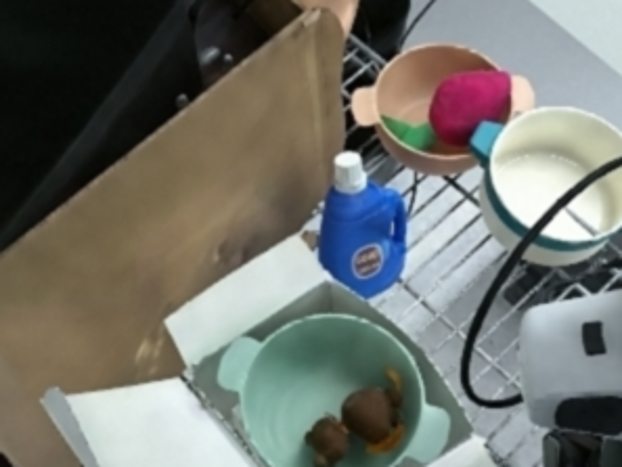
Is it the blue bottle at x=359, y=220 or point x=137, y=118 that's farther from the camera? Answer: blue bottle at x=359, y=220
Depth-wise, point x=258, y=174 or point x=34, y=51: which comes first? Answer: point x=34, y=51
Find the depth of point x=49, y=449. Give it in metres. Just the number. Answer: 0.676
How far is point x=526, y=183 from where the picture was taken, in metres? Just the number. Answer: 0.840
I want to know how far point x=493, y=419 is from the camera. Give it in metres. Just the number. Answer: 1.496
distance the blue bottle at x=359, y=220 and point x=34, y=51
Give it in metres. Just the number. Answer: 0.272
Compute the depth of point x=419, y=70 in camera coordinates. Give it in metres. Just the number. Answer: 0.873
